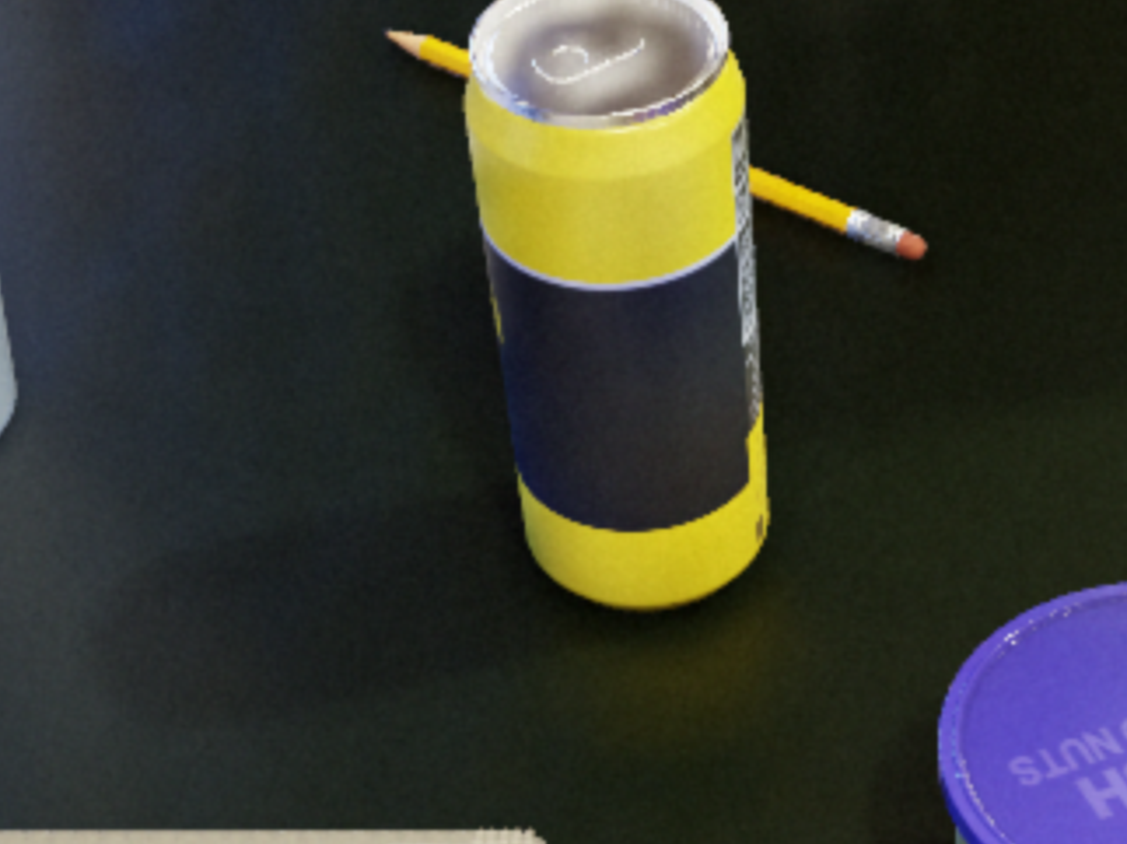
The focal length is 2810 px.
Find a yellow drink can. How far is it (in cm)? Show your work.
Pixel: (663, 239)
Edges: (493, 295), (755, 280)
Apparent size = √((755 − 493)² + (295 − 280)²) = 262 px
Physical size ≈ 5.6 cm
Depth = focal length × physical size / apparent size = 2810 × 5.6 / 262 = 60.1 cm
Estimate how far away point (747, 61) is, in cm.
81.3
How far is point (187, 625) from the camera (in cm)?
66.2
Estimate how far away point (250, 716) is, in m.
0.642
